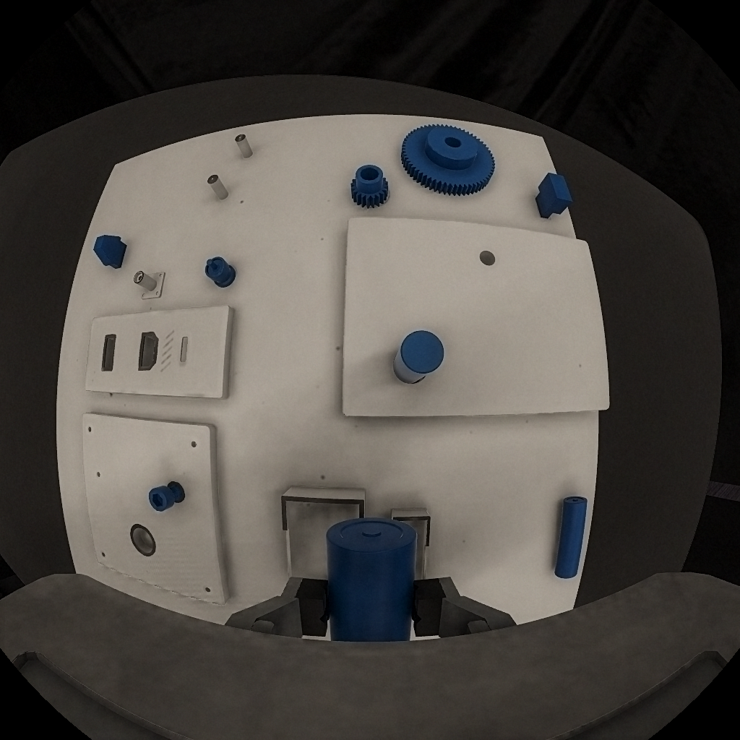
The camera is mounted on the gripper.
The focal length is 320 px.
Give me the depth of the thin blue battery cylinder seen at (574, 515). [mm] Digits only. 140
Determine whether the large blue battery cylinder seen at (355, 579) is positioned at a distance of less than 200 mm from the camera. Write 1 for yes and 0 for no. 1
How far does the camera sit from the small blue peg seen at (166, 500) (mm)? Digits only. 129
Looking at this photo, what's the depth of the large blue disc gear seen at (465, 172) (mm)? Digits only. 169
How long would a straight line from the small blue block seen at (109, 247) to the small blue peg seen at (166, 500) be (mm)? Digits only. 170
